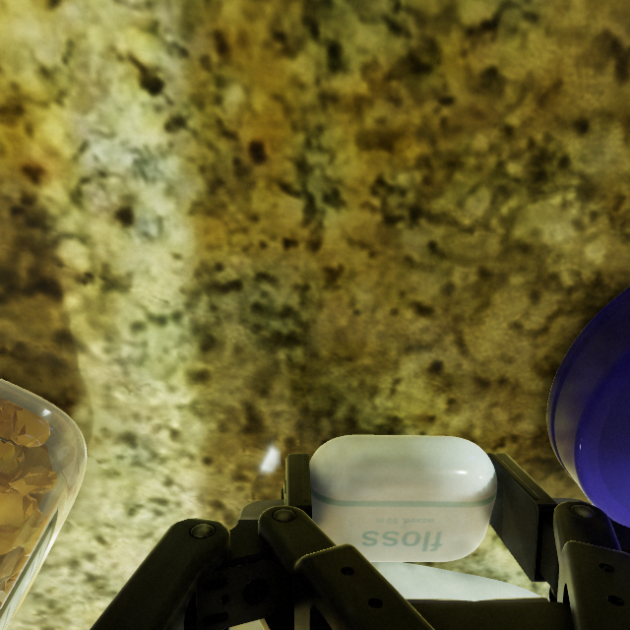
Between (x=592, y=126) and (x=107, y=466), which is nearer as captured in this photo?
(x=592, y=126)

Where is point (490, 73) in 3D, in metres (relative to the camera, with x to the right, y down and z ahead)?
(0.048, -0.065, 0.131)

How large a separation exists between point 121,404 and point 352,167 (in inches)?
4.51

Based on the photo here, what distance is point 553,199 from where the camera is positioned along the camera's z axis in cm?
14.7

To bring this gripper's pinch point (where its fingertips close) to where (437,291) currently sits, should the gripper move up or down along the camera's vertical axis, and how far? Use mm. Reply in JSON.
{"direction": "up", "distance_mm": 62}

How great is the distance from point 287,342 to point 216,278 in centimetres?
3.2

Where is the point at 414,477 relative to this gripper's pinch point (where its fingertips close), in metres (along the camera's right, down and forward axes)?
(0.002, -0.007, -0.025)

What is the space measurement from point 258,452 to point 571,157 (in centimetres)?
14.5

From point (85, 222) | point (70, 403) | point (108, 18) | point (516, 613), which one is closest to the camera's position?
point (516, 613)

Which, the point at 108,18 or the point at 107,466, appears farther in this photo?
the point at 107,466

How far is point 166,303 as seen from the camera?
158 millimetres

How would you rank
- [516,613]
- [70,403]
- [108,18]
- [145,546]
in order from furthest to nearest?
1. [145,546]
2. [70,403]
3. [108,18]
4. [516,613]

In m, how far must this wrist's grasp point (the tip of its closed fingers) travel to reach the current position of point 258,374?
0.058

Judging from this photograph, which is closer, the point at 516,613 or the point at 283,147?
the point at 516,613

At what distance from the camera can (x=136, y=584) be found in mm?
90

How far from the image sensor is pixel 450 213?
14.8cm

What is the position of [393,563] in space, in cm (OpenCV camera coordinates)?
(3.4, 10.9, 21.2)

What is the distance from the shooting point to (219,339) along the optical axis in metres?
0.164

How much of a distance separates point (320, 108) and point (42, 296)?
0.104 meters

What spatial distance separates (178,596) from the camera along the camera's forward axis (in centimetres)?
8.8

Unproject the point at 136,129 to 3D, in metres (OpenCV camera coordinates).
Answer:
(-0.050, -0.052, 0.135)

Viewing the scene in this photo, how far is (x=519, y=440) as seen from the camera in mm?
187

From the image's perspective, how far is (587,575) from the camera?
0.285 ft

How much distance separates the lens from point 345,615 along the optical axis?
78mm

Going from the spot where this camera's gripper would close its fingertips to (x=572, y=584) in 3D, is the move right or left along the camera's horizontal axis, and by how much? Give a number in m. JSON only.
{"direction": "right", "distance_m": 0.019}

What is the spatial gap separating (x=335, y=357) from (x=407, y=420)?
3.9 cm

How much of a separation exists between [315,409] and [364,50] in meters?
0.117
